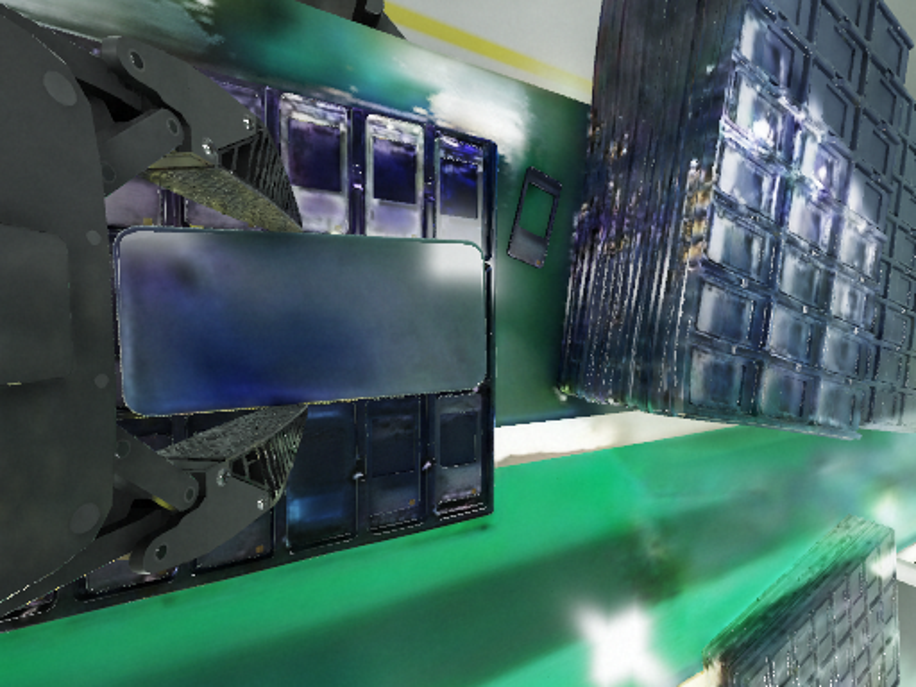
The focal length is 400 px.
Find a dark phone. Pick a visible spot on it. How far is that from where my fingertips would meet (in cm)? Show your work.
Where the fingertips would meet: pixel (306, 319), depth ≈ 19.6 cm
Dark phone: pixel (183, 349), depth ≈ 16.5 cm
Ahead = object depth − fingertip depth = 16.5 − 19.6 = -3.1 cm
Right of the fingertips ≈ -3.9 cm
Down from the fingertips ≈ 1.5 cm
Total distance = √(ahead² + right² + down²) = √((-3.1)² + (-3.9)² + 1.5²) = 5.2 cm
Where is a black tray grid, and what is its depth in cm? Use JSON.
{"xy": [337, 469], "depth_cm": 35.1}
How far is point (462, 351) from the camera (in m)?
0.205
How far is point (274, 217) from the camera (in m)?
0.157
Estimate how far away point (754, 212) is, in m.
0.402
